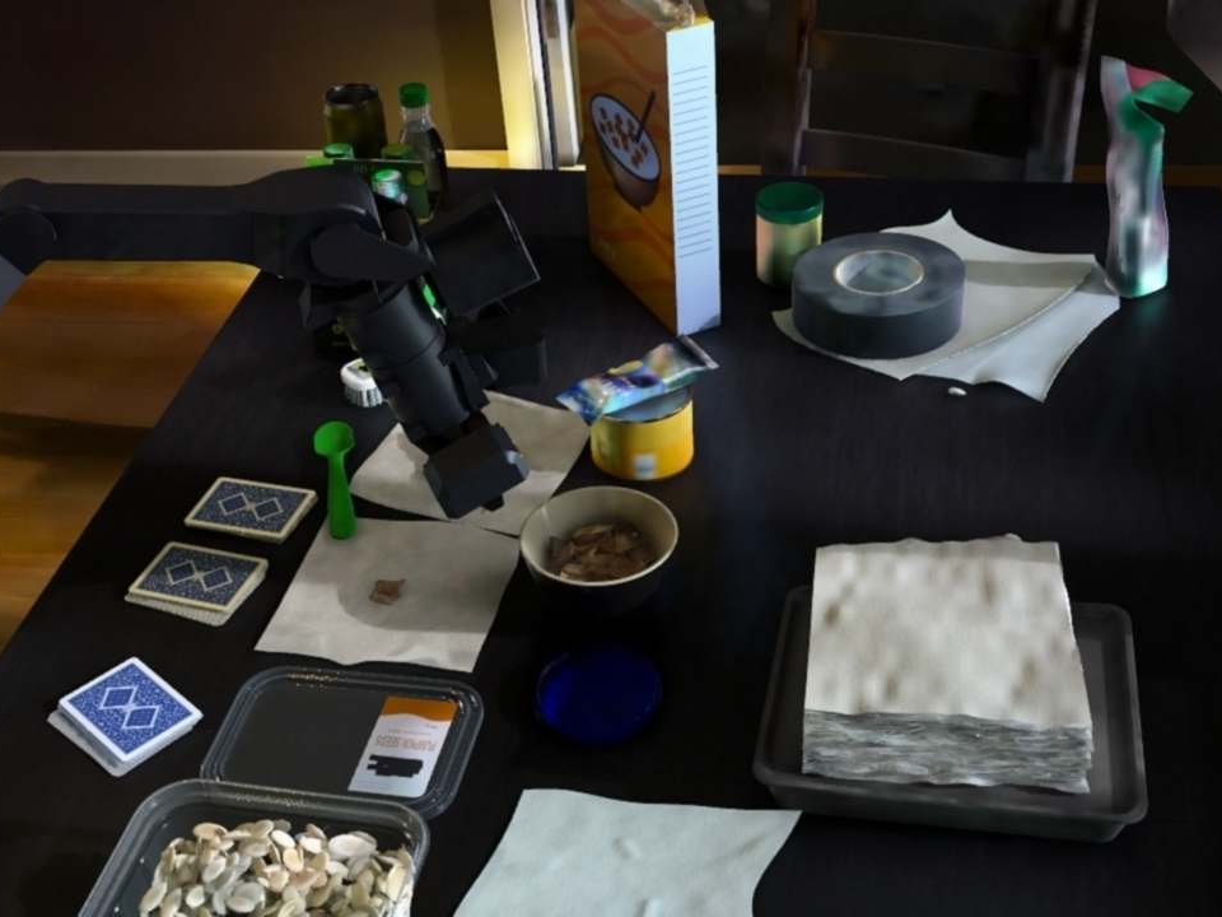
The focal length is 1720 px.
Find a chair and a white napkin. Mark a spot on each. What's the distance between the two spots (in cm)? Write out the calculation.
Chair: at (1057, 133), depth ≈ 206.5 cm
White napkin: at (323, 587), depth ≈ 129.6 cm
Offset in the image plane ≈ 90.7 cm
Depth offset = 206.5 - 129.6 = 76.9 cm
Total distance = √(offset in the image plane² + depth offset²) = √(90.7² + 76.9²) = 118.9 cm
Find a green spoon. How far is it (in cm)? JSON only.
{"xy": [343, 513], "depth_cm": 136.0}
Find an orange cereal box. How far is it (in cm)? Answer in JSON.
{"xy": [668, 98], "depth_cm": 142.8}
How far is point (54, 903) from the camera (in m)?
1.065
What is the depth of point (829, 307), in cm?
150.3
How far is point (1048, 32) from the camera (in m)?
2.028
